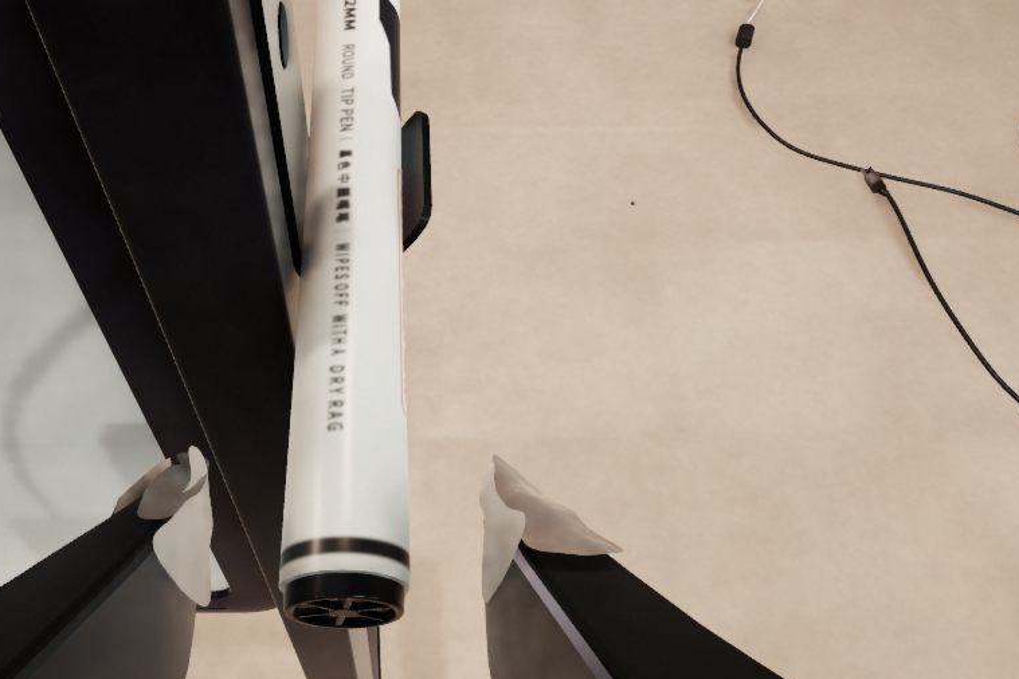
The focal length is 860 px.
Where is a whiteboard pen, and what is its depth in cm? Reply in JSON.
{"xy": [349, 525], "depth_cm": 9.7}
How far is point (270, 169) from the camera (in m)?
0.109
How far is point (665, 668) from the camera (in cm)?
6.4
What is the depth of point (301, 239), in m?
0.129
